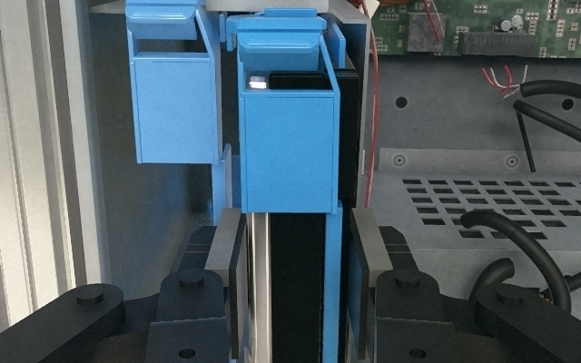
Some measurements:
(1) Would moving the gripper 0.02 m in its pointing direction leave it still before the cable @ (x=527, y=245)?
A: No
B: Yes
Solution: B
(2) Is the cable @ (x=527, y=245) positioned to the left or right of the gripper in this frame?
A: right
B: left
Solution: A
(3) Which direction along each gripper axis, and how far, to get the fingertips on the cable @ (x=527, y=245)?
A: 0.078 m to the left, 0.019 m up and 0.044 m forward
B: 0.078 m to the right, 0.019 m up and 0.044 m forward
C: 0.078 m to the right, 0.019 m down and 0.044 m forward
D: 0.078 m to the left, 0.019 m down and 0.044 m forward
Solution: C
